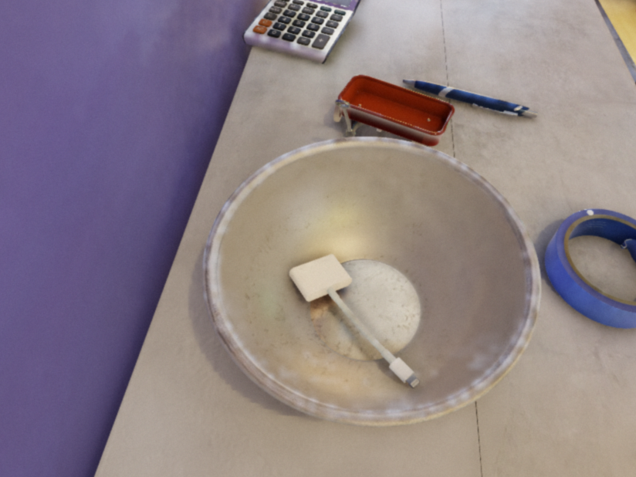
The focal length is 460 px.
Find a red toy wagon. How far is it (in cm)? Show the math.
Pixel: (420, 115)
Edge pixels: (337, 99), (442, 134)
Apparent size = √((442 − 337)² + (134 − 99)²) = 111 px
True size ≈ 9.5 cm
Distance from the camera = focal length × true size / apparent size = 460 × 9.5 / 111 = 39.4 cm
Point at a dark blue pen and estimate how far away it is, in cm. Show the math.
Pixel: (444, 92)
Edge pixels: (403, 81), (536, 116)
Apparent size = √((536 − 403)² + (116 − 81)²) = 138 px
True size ≈ 14.3 cm
Distance from the camera = focal length × true size / apparent size = 460 × 14.3 / 138 = 47.7 cm
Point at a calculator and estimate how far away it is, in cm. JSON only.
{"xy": [316, 10], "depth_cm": 54.3}
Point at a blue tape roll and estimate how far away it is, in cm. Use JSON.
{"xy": [615, 313], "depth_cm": 32.4}
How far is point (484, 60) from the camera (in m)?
0.535
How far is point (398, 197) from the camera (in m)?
0.351
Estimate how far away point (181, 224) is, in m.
0.391
